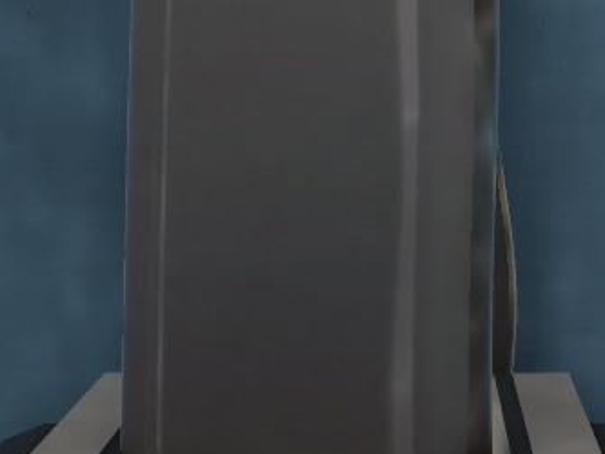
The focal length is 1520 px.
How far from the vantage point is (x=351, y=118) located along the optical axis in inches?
4.25

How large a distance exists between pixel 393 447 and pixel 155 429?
1.7 cm

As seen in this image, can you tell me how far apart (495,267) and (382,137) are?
0.04 metres

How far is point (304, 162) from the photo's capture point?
10.8 centimetres

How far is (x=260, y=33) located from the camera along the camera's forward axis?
0.361ft

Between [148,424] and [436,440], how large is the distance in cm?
2.0

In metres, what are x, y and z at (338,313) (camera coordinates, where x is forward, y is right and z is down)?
(0.107, 0.003, 0.006)

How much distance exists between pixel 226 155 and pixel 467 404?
25 millimetres

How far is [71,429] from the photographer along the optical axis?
118 millimetres

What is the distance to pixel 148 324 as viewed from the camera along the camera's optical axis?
109 millimetres

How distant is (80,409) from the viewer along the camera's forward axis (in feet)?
0.41

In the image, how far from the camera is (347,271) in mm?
107

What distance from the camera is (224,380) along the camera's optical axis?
10.7 cm

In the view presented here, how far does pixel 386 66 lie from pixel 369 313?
0.058ft

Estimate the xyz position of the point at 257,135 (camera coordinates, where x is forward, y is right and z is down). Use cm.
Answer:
(10.9, -0.3, -0.7)

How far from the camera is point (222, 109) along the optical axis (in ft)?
0.36

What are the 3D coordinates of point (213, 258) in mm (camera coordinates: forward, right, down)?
(108, -6, 2)
